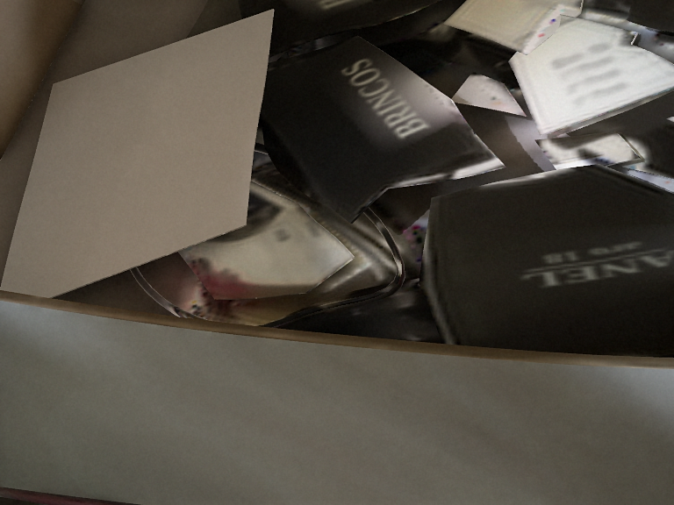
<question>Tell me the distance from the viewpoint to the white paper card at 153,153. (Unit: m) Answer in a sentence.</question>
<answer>The z-distance from the camera to the white paper card at 153,153 is 0.450 m.</answer>
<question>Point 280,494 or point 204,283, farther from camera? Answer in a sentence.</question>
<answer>For point 280,494 versus point 204,283, the deeper object is point 204,283.</answer>
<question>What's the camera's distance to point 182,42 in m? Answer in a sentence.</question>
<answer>Point 182,42 has a depth from the camera of 0.479 m.</answer>
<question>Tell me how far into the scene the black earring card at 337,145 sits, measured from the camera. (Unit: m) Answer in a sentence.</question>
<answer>The depth of the black earring card at 337,145 is 0.428 m.</answer>
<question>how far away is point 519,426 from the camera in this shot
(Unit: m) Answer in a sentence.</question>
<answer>Point 519,426 sits 0.297 m from the camera.</answer>
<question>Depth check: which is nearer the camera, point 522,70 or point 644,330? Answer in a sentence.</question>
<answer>Checking point 522,70 against point 644,330, the one with less depth is point 644,330.</answer>
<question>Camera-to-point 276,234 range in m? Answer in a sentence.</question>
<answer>The distance between the lens and point 276,234 is 0.429 m.</answer>
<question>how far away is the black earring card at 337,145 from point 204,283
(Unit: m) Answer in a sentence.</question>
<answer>A string stretched from point 204,283 to the black earring card at 337,145 would measure 0.050 m.</answer>
